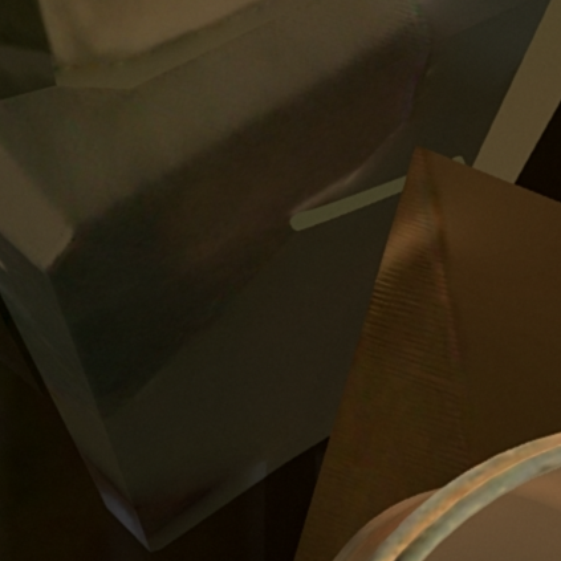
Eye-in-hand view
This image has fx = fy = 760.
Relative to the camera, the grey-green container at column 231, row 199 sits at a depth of 34.5 centimeters.
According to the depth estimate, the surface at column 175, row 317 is 40.6 centimeters from the camera.
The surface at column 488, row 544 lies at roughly 22.5 centimeters from the camera.
